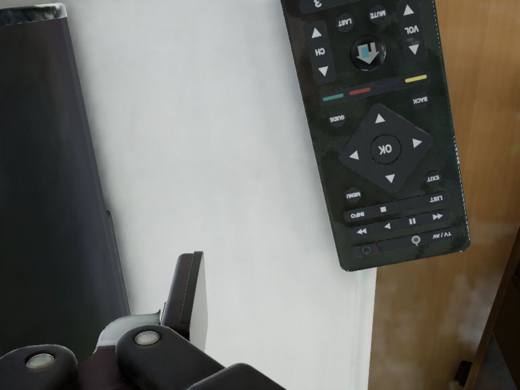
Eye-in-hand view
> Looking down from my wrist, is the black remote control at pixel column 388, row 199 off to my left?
no
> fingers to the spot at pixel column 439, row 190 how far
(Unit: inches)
approx. 4 inches
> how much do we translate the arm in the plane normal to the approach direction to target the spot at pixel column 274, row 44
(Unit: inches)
left 1 inch, up 2 inches
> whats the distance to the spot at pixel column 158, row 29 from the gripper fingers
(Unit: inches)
approx. 6 inches
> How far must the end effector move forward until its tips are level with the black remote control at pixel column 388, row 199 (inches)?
approx. 3 inches
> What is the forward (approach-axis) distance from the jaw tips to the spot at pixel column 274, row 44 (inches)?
approx. 4 inches
